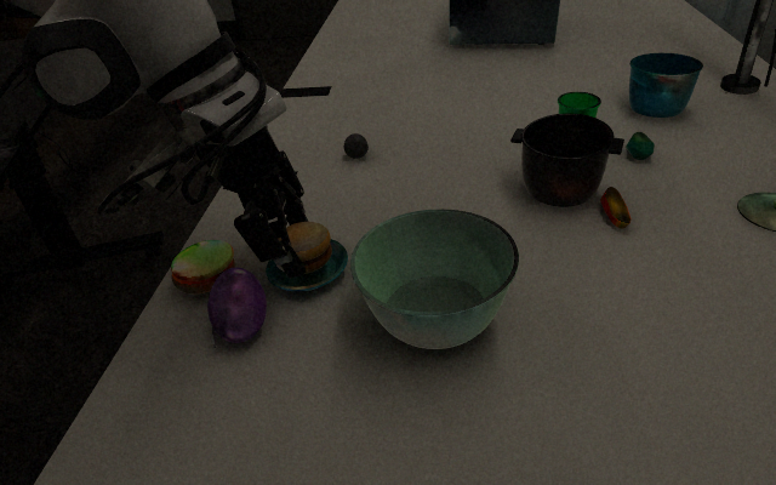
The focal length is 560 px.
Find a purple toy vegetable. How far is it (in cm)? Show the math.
Pixel: (228, 319)
Opposite edges: (231, 268), (242, 341)
Span in the image = sqrt((242 - 231)^2 + (341 - 268)^2) = 74 px
Actual span ≈ 7.7 cm
Distance = focal length * actual span / span in the image = 560 * 7.7 / 74 = 58.3 cm
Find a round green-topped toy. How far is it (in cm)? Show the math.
Pixel: (199, 264)
Opposite edges: (170, 271), (233, 250)
Span in the image = sqrt((233 - 170)^2 + (271 - 250)^2) = 66 px
Actual span ≈ 7.5 cm
Distance = focal length * actual span / span in the image = 560 * 7.5 / 66 = 63.6 cm
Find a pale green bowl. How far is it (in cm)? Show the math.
Pixel: (433, 301)
Opposite edges: (361, 237), (500, 307)
Span in the image = sqrt((500 - 361)^2 + (307 - 237)^2) = 156 px
Actual span ≈ 16.0 cm
Distance = focal length * actual span / span in the image = 560 * 16.0 / 156 = 57.4 cm
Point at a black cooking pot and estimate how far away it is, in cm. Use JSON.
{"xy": [560, 165], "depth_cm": 68.8}
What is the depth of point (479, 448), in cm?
46.3
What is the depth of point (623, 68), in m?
1.113
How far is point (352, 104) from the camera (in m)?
1.075
